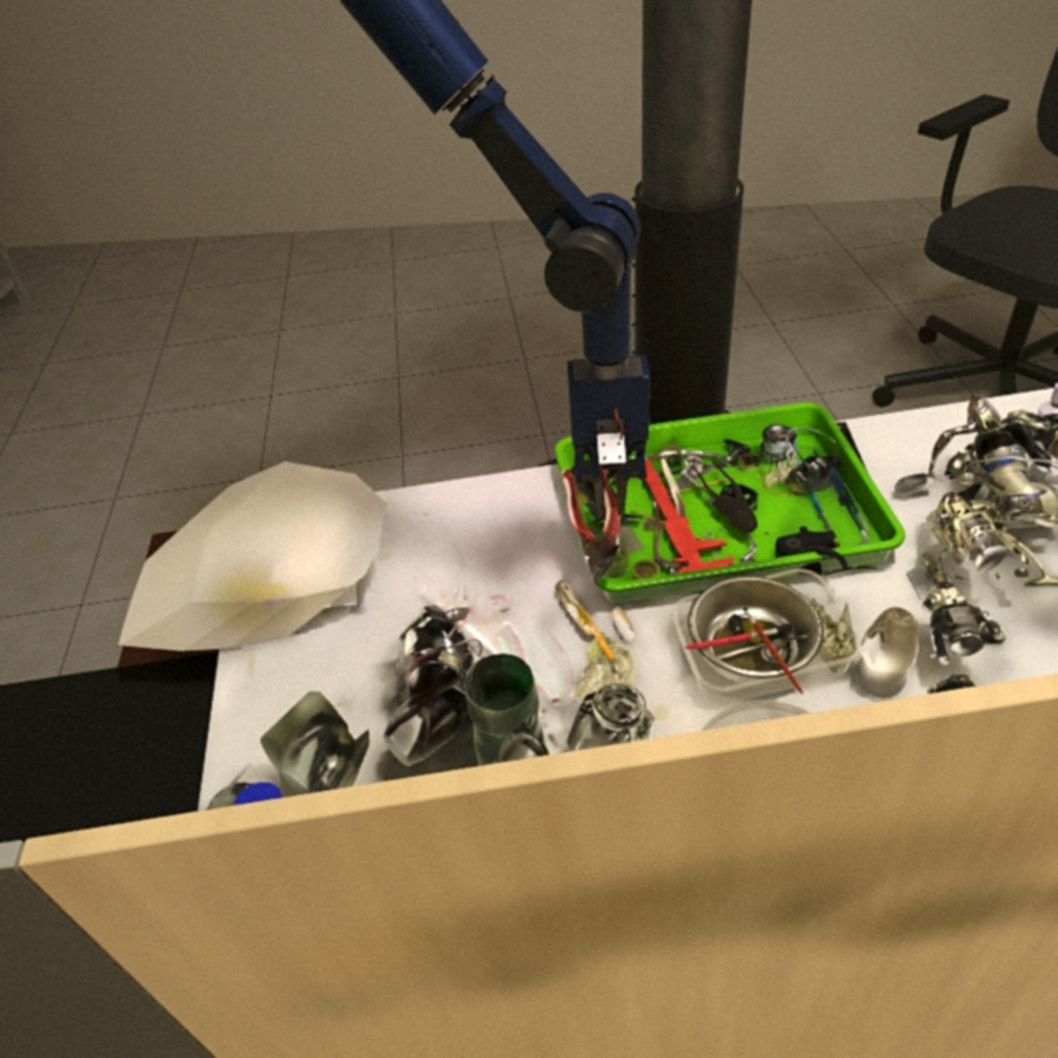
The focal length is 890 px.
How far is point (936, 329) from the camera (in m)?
2.587
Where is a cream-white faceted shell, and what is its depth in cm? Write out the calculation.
Location: (234, 593)
Edges: (151, 647), (361, 479)
Size in the image = sqrt((361 - 151)^2 + (647 - 479)^2) = 269 px
True size: about 32.0 cm
Distance = focal length * true size / size in the image = 890 * 32.0 / 269 = 105.9 cm
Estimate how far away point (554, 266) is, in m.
0.735
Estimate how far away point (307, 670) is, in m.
1.007
